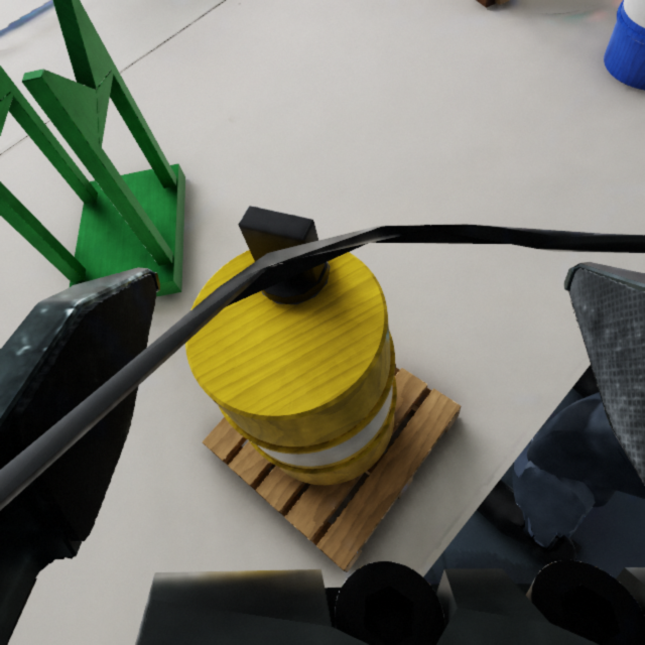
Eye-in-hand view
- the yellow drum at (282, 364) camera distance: 13.6 cm.
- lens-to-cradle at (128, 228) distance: 29.5 cm.
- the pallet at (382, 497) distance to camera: 19.9 cm.
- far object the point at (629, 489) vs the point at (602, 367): The point at (629, 489).
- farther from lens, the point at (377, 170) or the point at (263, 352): The point at (377, 170).
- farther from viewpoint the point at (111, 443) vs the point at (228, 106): The point at (228, 106).
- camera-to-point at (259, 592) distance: 2.5 cm.
